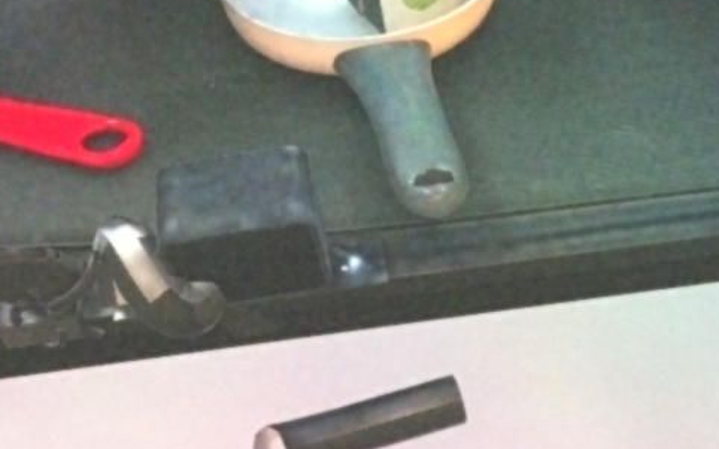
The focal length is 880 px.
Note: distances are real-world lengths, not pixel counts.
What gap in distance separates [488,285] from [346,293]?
47 mm

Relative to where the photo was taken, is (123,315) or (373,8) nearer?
(123,315)

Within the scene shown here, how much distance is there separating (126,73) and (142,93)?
0.056ft

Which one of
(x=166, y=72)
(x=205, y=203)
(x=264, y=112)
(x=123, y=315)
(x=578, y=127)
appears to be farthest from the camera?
(x=166, y=72)

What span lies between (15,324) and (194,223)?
0.243 feet

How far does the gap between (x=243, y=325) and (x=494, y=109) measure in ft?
0.414

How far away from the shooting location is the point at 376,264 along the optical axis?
11.31 inches

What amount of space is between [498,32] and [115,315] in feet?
0.647

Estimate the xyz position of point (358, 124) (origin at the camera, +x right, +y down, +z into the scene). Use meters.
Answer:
(0.000, -0.038, 0.337)

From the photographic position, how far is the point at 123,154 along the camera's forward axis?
32.6 cm

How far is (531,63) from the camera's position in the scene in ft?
1.166

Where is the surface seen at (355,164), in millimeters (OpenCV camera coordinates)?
(-1, -22, 321)

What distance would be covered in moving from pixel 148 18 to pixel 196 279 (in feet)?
0.602

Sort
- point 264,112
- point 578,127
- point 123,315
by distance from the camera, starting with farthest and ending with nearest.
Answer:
point 264,112 > point 578,127 > point 123,315

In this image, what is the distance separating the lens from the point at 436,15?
364 millimetres

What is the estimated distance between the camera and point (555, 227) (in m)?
0.293

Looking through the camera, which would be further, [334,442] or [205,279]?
[334,442]

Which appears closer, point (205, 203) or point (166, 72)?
point (205, 203)

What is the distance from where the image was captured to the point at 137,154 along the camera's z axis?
33.2 centimetres

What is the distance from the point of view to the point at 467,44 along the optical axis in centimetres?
36.8

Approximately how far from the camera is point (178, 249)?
0.805 ft

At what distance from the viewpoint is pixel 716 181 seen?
0.299m

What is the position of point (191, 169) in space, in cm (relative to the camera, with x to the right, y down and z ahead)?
(-4.8, -1.6, 25.3)
